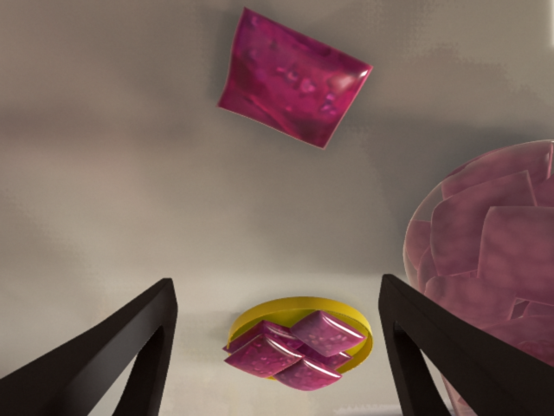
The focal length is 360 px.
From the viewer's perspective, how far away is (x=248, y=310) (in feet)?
0.866

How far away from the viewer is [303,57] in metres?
0.138

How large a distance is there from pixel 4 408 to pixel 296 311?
0.223 metres

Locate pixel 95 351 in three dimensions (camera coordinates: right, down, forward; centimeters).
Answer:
(-3.5, 2.8, 7.1)

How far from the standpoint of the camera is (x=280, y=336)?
0.882ft

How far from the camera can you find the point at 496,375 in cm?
6.1

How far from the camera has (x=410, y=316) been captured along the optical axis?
0.092 meters

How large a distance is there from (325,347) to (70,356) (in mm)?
233

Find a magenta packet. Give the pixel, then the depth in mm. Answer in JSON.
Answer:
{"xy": [294, 79], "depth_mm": 142}

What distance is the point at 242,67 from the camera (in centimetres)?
14.0

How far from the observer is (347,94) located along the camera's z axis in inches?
5.86

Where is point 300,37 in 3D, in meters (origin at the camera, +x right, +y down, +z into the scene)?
(0.009, -0.064, 0.137)

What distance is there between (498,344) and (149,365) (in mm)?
86

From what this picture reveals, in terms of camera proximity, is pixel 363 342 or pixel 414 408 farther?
pixel 363 342

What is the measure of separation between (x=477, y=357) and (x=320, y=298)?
0.632 feet

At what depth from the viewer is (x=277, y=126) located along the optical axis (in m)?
0.157

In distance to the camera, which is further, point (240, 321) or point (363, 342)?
point (363, 342)

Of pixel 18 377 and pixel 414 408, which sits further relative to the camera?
pixel 414 408
